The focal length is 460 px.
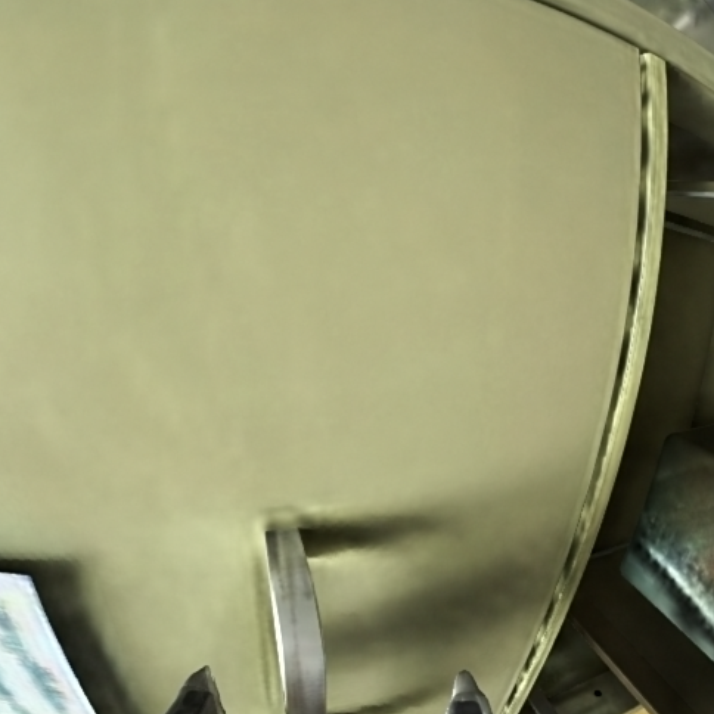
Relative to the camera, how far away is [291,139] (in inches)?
3.12

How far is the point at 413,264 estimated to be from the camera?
0.092 m

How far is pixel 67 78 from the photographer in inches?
2.52

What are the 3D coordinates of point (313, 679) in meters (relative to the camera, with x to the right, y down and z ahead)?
(-0.009, 0.065, 0.078)

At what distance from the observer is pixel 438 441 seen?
0.105 m

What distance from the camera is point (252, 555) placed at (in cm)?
10.0

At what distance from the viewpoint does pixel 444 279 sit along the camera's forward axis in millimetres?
94

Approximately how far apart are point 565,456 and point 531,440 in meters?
0.015

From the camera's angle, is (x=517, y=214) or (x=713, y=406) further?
(x=713, y=406)

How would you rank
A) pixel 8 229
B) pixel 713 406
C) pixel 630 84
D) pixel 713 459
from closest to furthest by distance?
pixel 8 229, pixel 630 84, pixel 713 459, pixel 713 406

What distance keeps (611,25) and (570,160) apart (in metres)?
0.045

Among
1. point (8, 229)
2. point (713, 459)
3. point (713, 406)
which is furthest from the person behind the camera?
point (713, 406)

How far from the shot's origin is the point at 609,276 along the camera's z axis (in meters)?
0.106

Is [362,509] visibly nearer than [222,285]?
No

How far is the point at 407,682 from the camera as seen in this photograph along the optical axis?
0.427 ft

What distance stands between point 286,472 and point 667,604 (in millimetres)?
331

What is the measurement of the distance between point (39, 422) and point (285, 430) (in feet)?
0.174

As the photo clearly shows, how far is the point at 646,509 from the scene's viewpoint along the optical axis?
0.950 ft

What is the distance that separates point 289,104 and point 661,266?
0.338 meters

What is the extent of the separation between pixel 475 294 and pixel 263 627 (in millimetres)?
100

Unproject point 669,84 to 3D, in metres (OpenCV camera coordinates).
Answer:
(0.103, -0.092, 0.111)

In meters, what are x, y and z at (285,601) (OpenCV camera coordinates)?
(-0.014, 0.048, 0.081)
